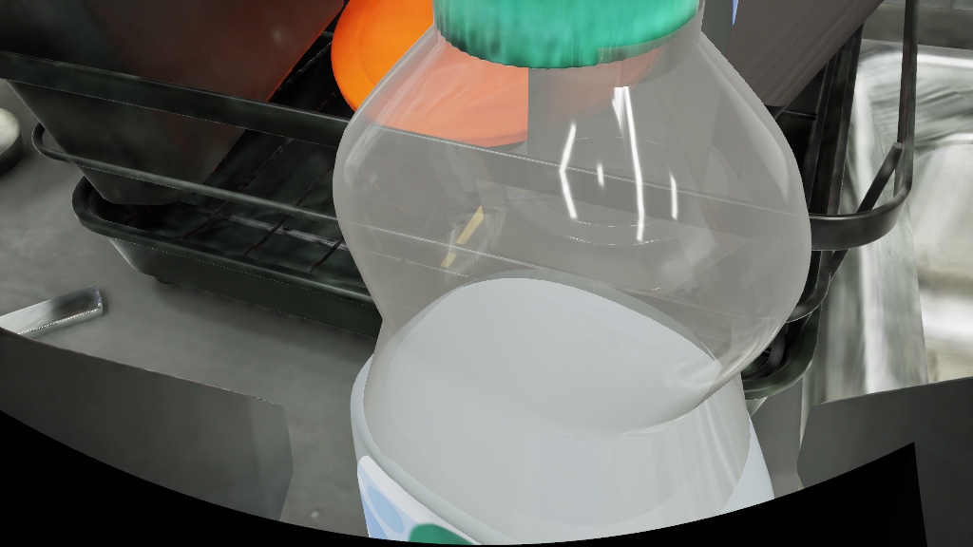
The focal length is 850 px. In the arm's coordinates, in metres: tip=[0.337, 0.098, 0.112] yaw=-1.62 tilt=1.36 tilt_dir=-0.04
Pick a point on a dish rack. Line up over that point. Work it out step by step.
Dish rack: pixel (150, 95)
Spot straight below the gripper: (543, 506)
Error right in the image ~ -0.109 m
Error up in the image ~ 0.148 m
Image right, in the arm's axes = (cos(yaw), sin(yaw)) = (cos(-1.62), sin(-1.62)) = (-0.049, -0.999)
Image up, in the arm's axes = (-sin(yaw), cos(yaw)) = (0.999, -0.049)
Move = error right * image right + error up * image up = -0.109 * (-0.049, -0.999) + 0.148 * (0.999, -0.049) = (0.153, 0.102) m
Goal = tip + move = (0.337, 0.098) + (0.153, 0.102) = (0.490, 0.200) m
Length of the move = sqrt(0.153**2 + 0.102**2) = 0.184 m
Lined up already (within 0.02 m)? 0.184 >= 0.02, so no
